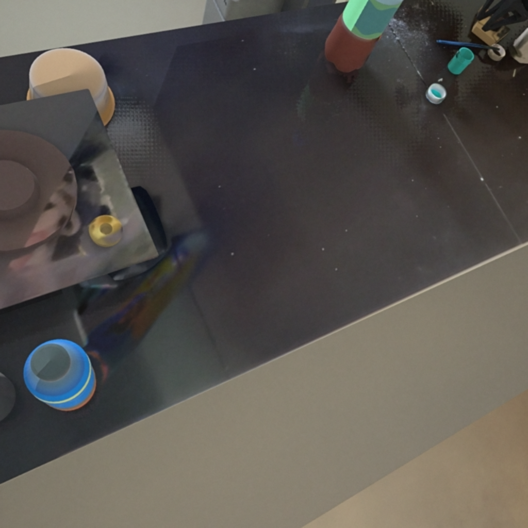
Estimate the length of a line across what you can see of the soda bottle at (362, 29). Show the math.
Real span ≈ 8.1 cm
Opposite edges: (339, 16), (378, 39)
Apparent span = √((378 - 339)² + (39 - 16)²) = 45 px
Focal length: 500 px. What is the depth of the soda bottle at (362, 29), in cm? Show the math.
Depth = focal length · real span / apparent span = 500 · 8.1 / 45 = 90.0 cm
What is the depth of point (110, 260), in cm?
63.9
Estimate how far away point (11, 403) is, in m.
0.61
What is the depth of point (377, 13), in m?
0.83
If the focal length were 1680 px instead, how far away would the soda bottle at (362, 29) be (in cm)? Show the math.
Depth = focal length · real span / apparent span = 1680 · 8.1 / 45 = 302.4 cm
